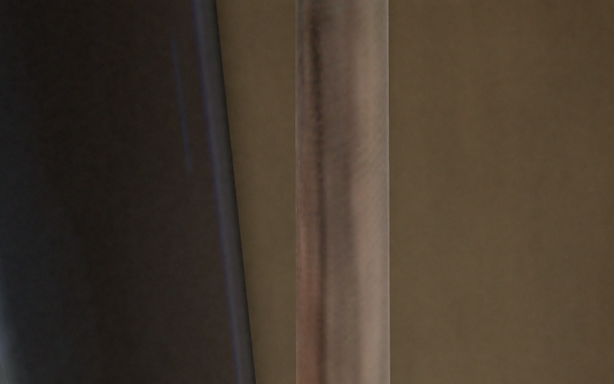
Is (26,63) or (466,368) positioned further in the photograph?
(466,368)

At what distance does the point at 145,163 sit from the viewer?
0.125 metres

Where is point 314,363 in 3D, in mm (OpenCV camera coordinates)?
(1, 19, 84)

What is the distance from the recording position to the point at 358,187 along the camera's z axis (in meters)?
0.083

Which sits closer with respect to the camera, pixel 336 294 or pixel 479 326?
pixel 336 294

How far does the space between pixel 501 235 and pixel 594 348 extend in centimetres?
4.3

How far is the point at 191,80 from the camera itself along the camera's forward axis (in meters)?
0.155

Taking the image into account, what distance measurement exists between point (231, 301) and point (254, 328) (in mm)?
25

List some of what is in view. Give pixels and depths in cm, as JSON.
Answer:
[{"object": "thick wooden stick", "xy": [346, 149], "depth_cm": 8.3}]

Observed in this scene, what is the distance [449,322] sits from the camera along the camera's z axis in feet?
0.664

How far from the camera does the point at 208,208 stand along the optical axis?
16.6 centimetres

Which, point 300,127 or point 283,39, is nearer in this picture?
point 300,127

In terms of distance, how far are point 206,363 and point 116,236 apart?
5.8 centimetres

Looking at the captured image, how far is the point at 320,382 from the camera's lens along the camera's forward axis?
0.083 metres

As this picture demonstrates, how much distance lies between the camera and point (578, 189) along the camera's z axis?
0.609 ft

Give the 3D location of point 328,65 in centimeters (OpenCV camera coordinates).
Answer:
(0.2, -1.4, 8.4)

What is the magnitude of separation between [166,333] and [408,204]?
0.080m

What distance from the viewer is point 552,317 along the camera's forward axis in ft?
0.652
